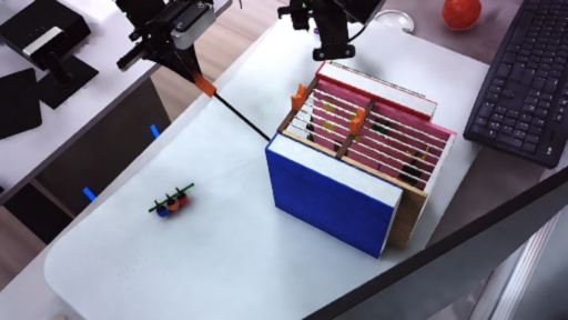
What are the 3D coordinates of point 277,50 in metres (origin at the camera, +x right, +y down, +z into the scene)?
(-0.012, -0.210, 0.866)

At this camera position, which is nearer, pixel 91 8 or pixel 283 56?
pixel 283 56

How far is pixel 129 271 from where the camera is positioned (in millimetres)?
649

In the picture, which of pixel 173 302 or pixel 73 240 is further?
pixel 73 240

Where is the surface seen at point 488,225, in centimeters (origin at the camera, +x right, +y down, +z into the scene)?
(10.2, 3.2, 22.5)

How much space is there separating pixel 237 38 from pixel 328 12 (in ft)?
4.540

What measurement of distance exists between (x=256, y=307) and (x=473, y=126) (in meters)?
0.426

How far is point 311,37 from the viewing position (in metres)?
0.880

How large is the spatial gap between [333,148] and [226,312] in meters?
0.292

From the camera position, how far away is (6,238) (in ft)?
5.239

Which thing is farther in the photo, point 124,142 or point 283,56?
point 124,142

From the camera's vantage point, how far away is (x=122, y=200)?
2.337 feet

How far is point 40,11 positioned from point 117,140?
325 mm

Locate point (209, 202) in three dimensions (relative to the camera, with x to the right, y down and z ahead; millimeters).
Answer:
(-116, 66, 700)

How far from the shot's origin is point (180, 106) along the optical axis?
6.132 ft

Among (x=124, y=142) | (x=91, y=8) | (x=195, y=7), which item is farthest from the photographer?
(x=124, y=142)

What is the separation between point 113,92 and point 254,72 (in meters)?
0.297

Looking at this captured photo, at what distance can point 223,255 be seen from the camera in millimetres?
652

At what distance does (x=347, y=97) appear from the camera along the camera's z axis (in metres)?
0.593

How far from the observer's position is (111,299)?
629 millimetres

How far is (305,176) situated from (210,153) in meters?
0.250

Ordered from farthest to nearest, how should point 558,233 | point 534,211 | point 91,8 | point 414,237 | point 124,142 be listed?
point 124,142, point 91,8, point 414,237, point 558,233, point 534,211

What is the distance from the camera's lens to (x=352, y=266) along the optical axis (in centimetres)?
63.1
